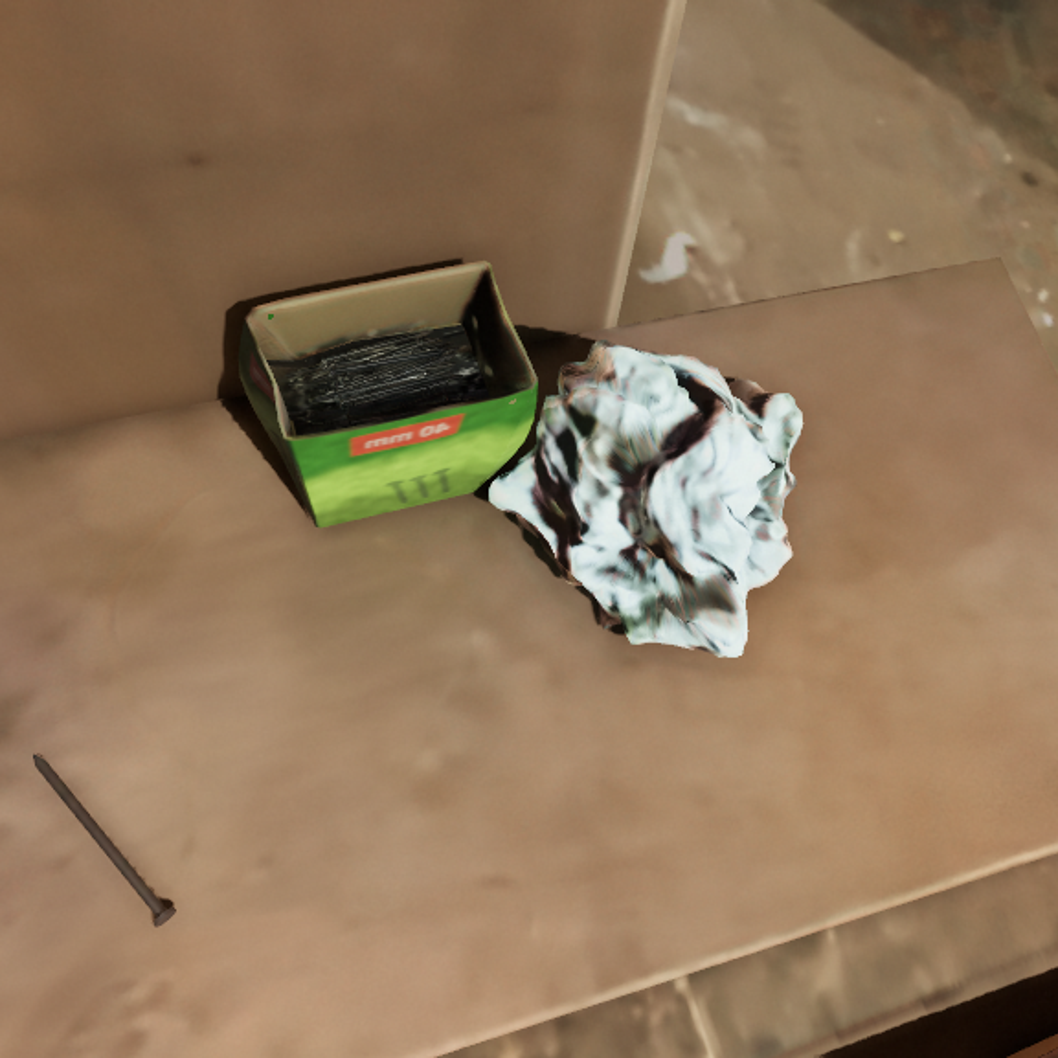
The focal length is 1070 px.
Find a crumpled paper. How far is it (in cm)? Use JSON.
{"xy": [675, 489], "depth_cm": 35.4}
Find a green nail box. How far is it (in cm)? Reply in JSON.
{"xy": [416, 469], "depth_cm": 35.7}
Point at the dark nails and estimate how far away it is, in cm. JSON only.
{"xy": [322, 412], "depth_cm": 34.1}
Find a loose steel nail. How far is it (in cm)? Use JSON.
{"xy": [149, 899], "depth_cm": 32.3}
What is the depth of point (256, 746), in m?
0.35
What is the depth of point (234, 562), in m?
0.37
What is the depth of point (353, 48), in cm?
26.9
